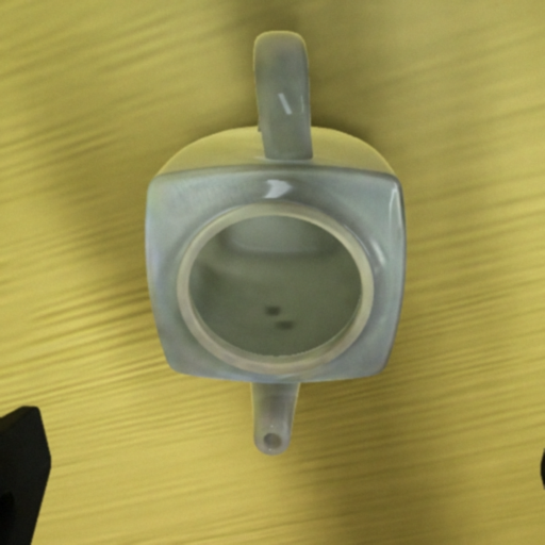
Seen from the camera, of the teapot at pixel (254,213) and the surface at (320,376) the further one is the surface at (320,376).
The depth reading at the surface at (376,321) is 16 cm.
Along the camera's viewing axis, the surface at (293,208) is 14 cm out.
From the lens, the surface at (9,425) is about 10 cm away.
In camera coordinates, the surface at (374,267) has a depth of 15 cm.
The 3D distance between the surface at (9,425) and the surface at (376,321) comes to 9 cm.
